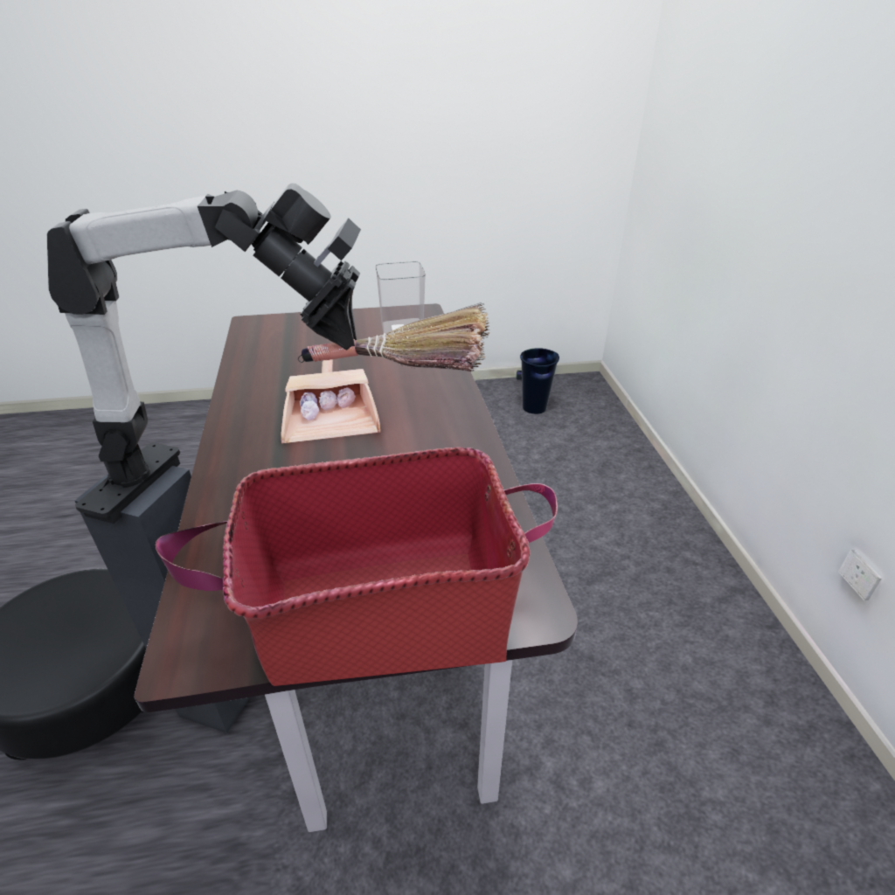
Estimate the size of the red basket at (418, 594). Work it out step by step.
Physical size ≈ 43.1 cm
Opposite edges: (183, 585), (529, 549)
Apparent size = sqrt((529 - 183)^2 + (585 - 549)^2) = 348 px
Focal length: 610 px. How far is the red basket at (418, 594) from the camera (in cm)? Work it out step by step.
Depth = focal length * physical size / apparent size = 610 * 43.1 / 348 = 75.5 cm
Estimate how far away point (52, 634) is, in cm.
146.6
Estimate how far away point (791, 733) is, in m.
1.488
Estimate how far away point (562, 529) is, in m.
2.064
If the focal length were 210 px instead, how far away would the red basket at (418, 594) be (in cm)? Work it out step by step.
Depth = focal length * physical size / apparent size = 210 * 43.1 / 348 = 26.0 cm
